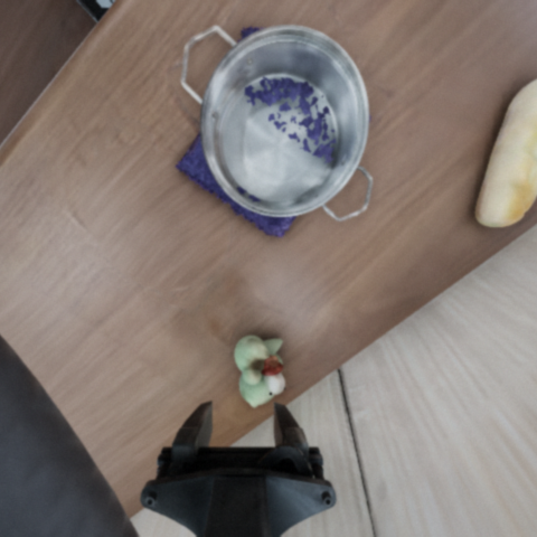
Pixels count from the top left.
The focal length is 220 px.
Prompt: Does the extended centerline of the gripper come within 1 cm of the light green toy? Answer yes or no.
Response: no

Prompt: Does the extended centerline of the gripper come within 3 cm of the surface at column 222, row 323? Answer yes or no.
Response: no

Prompt: Figure out whether the surface at column 515, row 244 lies left or right of the hand.
Response: right

